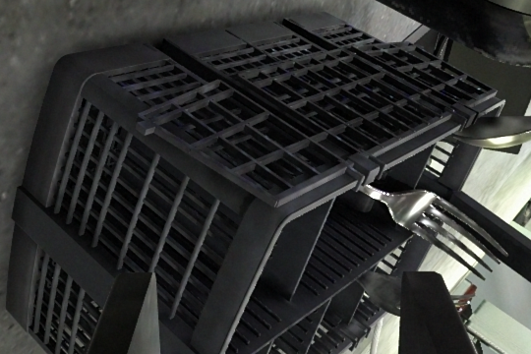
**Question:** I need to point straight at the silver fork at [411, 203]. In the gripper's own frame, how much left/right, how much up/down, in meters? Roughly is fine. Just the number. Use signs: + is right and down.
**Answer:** 0.07, 0.07

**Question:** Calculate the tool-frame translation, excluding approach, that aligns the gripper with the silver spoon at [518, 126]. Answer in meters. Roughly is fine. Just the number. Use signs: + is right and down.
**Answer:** 0.12, 0.03

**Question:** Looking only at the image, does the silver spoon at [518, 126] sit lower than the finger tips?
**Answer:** No.

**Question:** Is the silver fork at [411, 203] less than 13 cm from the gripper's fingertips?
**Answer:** No.

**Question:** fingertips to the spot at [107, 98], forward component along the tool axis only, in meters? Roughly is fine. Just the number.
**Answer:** 0.15

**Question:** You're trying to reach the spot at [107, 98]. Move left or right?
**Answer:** left

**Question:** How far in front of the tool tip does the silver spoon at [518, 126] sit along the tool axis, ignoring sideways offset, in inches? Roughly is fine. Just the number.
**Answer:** 9

